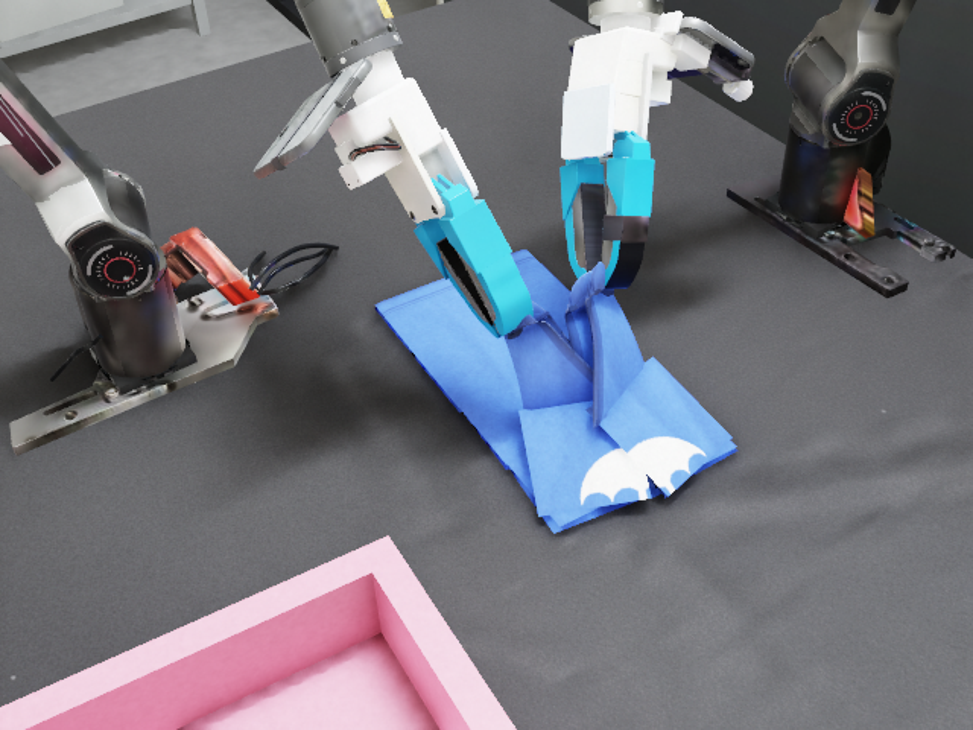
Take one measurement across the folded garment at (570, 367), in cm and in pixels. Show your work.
Physical size: about 14.3 cm
Edges: (480, 434), (628, 324)
Apparent size = sqrt((628 - 480)^2 + (434 - 324)^2) = 184 px
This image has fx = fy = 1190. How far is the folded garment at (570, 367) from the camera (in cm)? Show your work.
Distance = focal length * physical size / apparent size = 1190 * 14.3 / 184 = 92.5 cm
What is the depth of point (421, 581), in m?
0.823
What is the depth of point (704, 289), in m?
1.056
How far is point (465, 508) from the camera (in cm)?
87.2
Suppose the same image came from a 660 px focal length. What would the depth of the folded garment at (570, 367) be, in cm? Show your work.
Distance = focal length * physical size / apparent size = 660 * 14.3 / 184 = 51.3 cm
